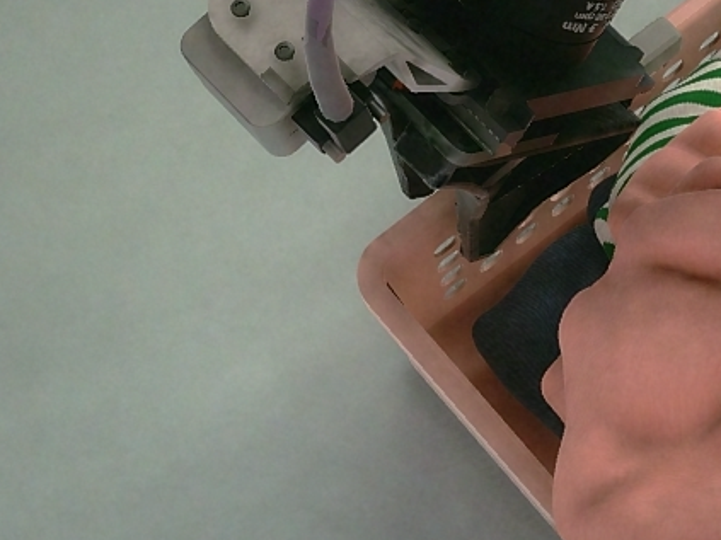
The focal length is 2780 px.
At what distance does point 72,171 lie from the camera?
3.429ft

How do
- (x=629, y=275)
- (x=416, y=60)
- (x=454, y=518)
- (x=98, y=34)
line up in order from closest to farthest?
(x=416, y=60) → (x=629, y=275) → (x=454, y=518) → (x=98, y=34)

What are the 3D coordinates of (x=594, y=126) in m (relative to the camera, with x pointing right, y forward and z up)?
(0.074, 0.882, 0.045)

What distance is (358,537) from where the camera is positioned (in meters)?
0.991

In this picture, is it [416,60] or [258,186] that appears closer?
[416,60]

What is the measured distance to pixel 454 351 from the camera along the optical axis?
39.78 inches

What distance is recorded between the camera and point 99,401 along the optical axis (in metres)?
1.013

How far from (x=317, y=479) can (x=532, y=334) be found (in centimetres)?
9.9

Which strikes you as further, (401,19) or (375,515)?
(375,515)

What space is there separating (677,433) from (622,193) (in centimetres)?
11.2

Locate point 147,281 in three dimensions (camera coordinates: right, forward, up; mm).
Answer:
(-79, 1028, -4)

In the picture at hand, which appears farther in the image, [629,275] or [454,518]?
[454,518]

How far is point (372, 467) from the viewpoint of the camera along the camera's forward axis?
100.0 centimetres

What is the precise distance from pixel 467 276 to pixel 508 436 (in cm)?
10.3

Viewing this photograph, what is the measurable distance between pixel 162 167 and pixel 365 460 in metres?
0.138

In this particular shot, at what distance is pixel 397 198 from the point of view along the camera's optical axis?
3.398 feet

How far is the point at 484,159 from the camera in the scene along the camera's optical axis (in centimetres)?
83.2

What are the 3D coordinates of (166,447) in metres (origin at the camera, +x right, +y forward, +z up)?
(-0.070, 1.006, -0.064)

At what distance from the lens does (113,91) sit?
1.056 meters

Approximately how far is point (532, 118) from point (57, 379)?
0.877 ft

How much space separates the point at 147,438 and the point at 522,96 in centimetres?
24.8

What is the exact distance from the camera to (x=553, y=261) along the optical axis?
38.44 inches

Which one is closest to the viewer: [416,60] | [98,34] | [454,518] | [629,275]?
[416,60]
